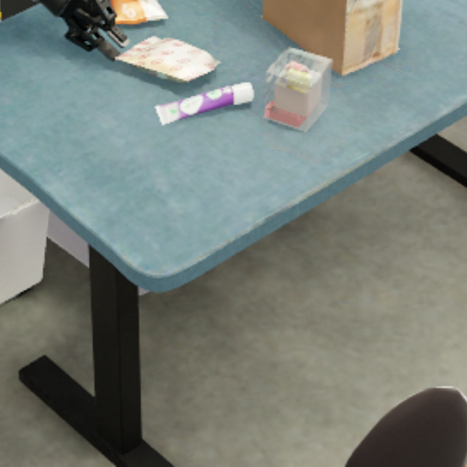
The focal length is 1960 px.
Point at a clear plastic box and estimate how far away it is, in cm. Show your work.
Pixel: (289, 103)
Opposite edges: (286, 125), (307, 52)
Size in pixels = sqrt((307 - 286)^2 + (125 - 52)^2) = 76 px
Actual size ≈ 12.7 cm
Distance from the camera = focal length * actual size / size in pixels = 1960 * 12.7 / 76 = 327.5 cm
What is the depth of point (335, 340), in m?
3.930
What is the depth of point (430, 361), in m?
3.874
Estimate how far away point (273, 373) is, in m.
3.864
